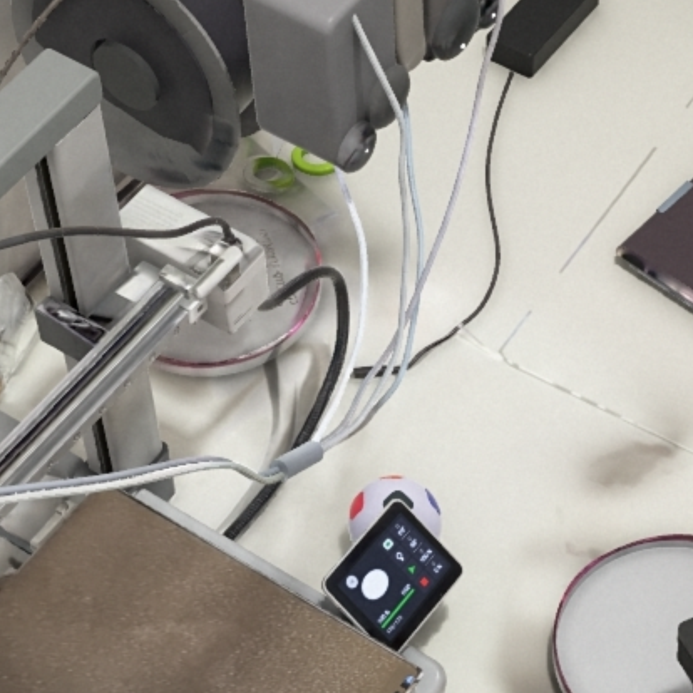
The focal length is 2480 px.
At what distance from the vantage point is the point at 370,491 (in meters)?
1.72

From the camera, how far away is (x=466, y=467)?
1810 mm

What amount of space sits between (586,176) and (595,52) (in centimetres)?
13.9

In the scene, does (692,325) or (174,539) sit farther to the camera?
(692,325)

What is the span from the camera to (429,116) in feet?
6.66

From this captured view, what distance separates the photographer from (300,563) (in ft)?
5.79

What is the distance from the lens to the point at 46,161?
1.49 metres

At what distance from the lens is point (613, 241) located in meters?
1.94

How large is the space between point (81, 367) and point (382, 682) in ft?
0.93

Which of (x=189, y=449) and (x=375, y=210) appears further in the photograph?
(x=375, y=210)

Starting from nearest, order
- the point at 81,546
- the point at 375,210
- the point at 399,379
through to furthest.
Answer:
1. the point at 399,379
2. the point at 81,546
3. the point at 375,210

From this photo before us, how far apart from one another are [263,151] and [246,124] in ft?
1.11

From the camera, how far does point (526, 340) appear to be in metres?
1.88

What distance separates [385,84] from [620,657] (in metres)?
0.46

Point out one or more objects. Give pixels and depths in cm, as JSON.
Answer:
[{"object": "thick black cable", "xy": [317, 270], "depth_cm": 174.1}, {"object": "black power brick", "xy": [553, 10], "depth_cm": 205.9}]

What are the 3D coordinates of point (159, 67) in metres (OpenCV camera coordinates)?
(-0.119, -0.178, 1.586)

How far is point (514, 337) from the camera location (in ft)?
6.18

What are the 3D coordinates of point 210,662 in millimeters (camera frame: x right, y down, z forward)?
(-89, 207, 1621)
